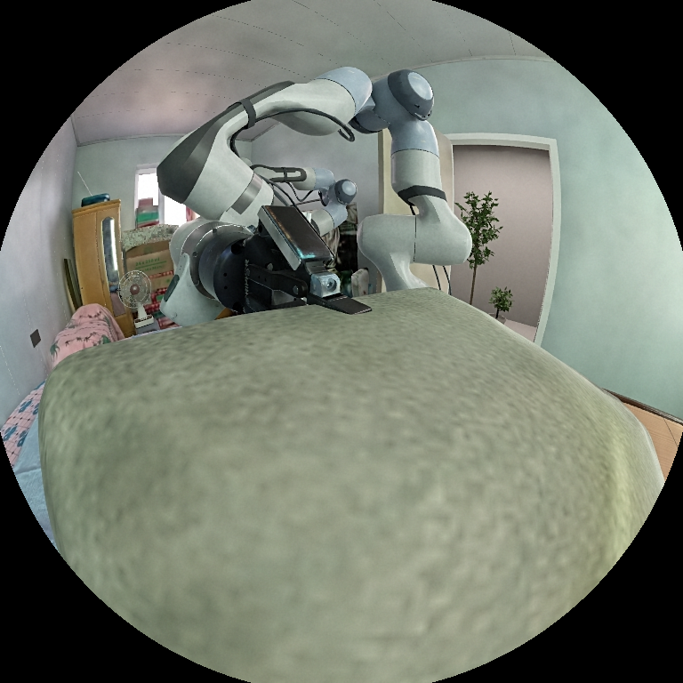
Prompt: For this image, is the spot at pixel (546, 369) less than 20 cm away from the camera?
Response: Yes.

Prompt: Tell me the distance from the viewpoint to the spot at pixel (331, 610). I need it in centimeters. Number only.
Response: 2.3

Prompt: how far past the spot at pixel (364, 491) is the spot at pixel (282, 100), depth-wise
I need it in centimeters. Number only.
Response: 16.9

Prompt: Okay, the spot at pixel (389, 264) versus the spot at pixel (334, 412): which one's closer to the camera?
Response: spot at pixel (334, 412)

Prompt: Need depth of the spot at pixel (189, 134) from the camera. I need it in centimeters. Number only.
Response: 17.1

